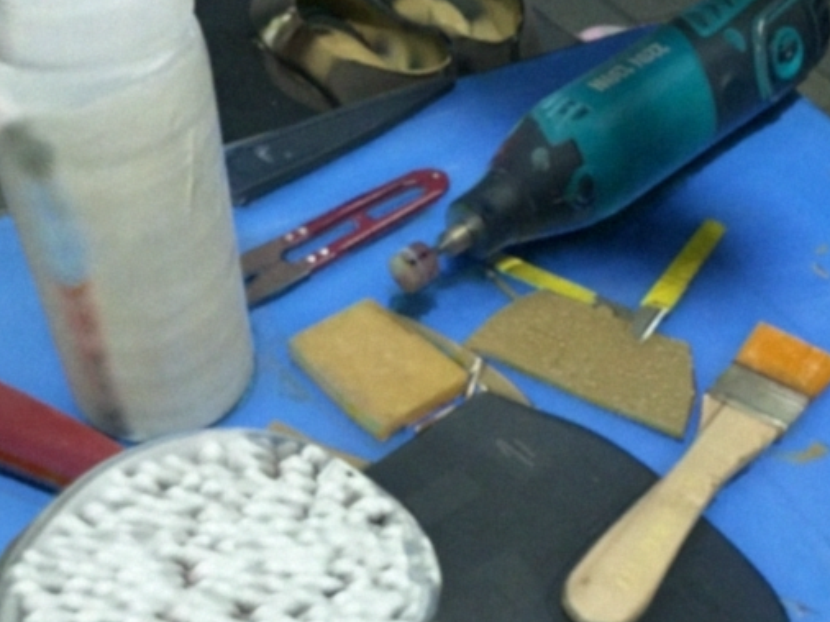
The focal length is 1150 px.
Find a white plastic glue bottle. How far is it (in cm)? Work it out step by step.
Pixel: (138, 337)
Endpoints: (21, 245), (232, 212)
Span in the image = √((232 - 21)² + (245 - 212)²) = 214 px
Actual span ≈ 6.3 cm
Depth = focal length × actual span / span in the image = 1150 × 6.3 / 214 = 33.9 cm
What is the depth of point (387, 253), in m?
0.445
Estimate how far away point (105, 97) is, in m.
0.289
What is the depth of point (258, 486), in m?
0.277
